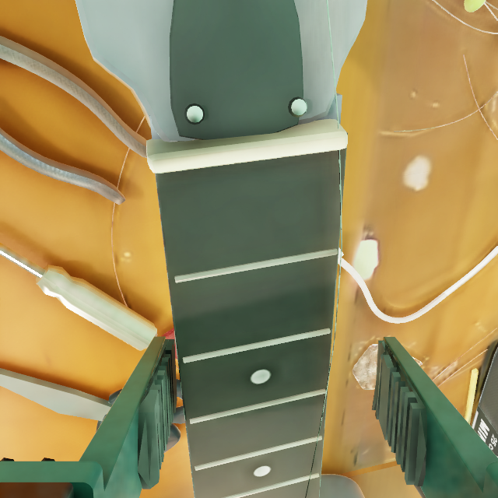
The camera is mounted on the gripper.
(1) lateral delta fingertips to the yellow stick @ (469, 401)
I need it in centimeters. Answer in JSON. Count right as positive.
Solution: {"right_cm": 16.1}
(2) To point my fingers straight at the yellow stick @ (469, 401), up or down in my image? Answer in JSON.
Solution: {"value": "down"}
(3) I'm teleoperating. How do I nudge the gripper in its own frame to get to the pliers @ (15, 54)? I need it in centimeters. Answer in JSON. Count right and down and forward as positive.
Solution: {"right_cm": -9.2, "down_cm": -10.7, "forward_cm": 3.2}
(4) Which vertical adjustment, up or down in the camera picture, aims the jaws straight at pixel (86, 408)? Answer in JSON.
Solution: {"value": "down"}
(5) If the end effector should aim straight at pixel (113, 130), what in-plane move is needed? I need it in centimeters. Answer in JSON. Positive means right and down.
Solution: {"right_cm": -6.3, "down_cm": -8.0}
